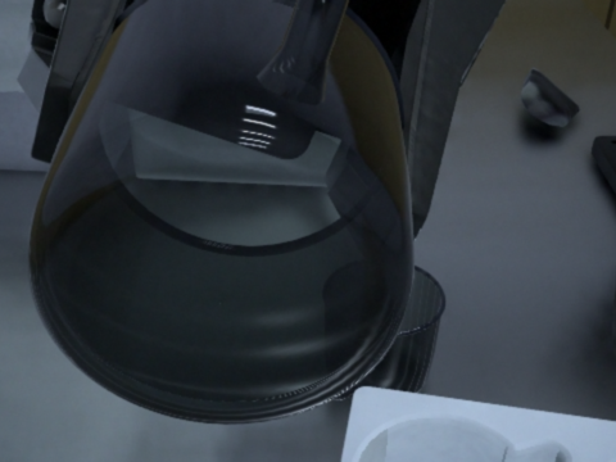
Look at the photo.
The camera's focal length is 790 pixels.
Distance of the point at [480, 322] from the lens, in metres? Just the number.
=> 0.410
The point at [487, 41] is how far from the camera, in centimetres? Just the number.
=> 75.4
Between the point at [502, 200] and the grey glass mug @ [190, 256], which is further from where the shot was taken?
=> point at [502, 200]
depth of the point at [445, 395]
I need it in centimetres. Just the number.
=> 36.6
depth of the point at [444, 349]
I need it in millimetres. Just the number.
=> 392
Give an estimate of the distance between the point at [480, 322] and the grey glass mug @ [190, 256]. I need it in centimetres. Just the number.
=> 33.6
